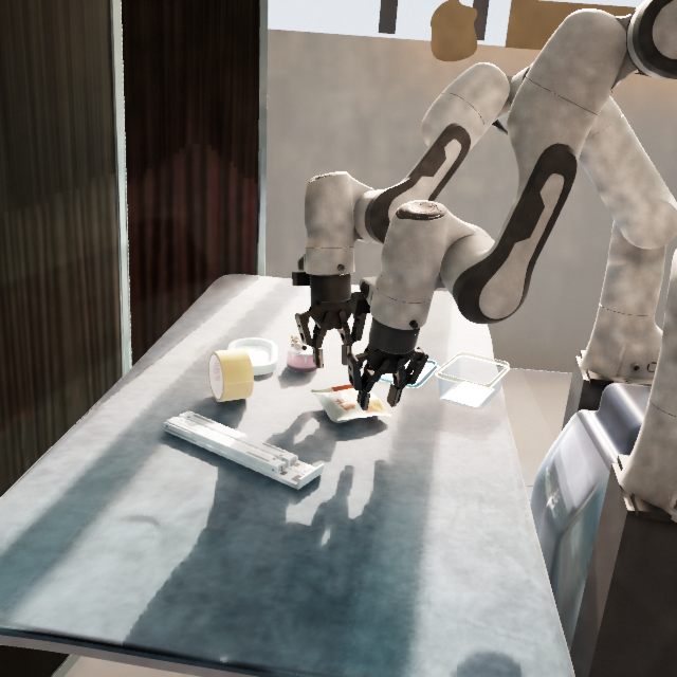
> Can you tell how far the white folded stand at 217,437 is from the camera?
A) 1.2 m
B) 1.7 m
A
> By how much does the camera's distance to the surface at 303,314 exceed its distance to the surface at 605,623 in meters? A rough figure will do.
0.2 m.
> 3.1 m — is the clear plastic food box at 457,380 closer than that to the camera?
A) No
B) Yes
B
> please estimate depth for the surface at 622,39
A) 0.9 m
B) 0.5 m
A
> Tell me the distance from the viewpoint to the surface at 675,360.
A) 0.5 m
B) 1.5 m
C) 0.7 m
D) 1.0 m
D
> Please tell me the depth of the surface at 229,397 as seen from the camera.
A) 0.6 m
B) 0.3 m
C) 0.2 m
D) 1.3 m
D
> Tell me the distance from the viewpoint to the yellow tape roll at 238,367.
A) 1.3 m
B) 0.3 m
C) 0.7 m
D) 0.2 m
A
